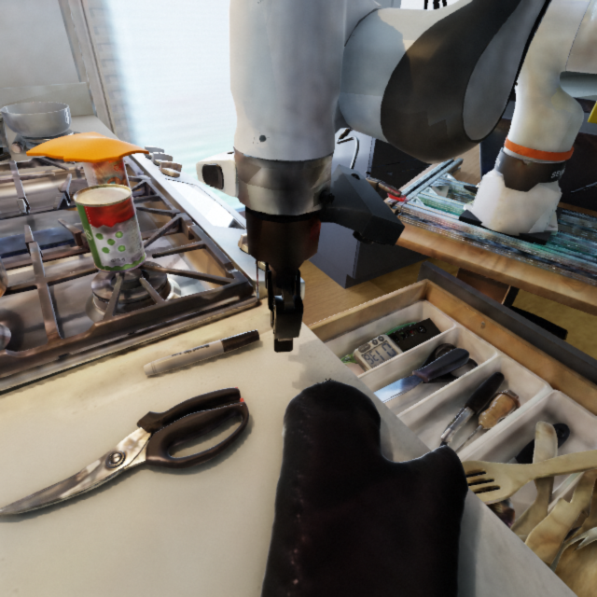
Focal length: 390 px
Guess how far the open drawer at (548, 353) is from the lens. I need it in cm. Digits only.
64.0

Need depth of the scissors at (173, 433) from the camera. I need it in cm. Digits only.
40.1

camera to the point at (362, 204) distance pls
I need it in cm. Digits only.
34.8

